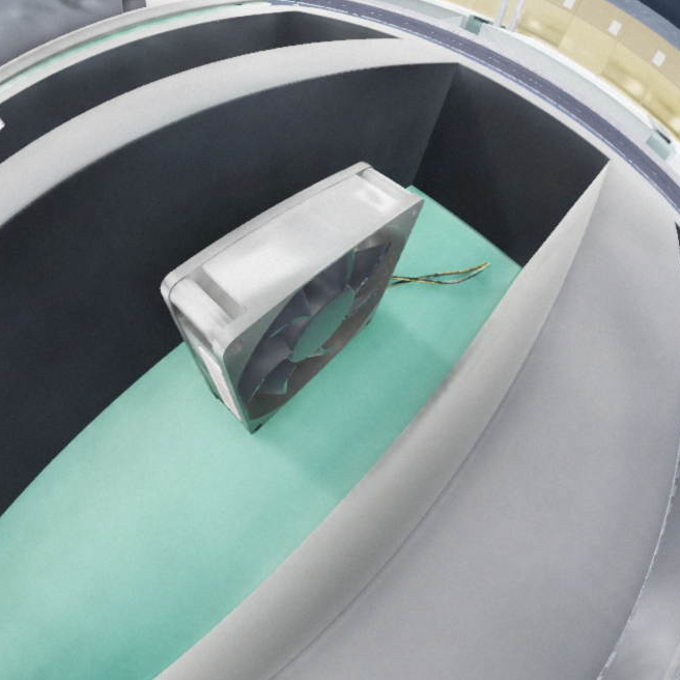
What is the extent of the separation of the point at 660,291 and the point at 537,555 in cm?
9.5

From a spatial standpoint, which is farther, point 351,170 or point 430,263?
point 430,263

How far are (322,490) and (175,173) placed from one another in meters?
0.126

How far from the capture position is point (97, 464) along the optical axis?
0.392 ft

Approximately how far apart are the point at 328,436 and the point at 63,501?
12.6 cm

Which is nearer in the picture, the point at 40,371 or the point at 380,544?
the point at 380,544

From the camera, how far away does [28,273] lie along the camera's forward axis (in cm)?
6.5

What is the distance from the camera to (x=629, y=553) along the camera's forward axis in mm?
38

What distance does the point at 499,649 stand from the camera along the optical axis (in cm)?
3.0

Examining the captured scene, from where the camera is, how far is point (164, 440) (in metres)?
0.131

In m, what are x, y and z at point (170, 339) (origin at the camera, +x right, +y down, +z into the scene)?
(-0.075, -0.001, 0.142)

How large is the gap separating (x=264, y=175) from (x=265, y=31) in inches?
7.10

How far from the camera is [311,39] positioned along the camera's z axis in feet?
0.644

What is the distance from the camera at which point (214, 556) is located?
11.2 centimetres

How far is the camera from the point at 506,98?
149mm

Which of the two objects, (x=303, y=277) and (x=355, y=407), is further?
(x=355, y=407)

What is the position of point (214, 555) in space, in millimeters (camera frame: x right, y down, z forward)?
(-50, 84, 113)
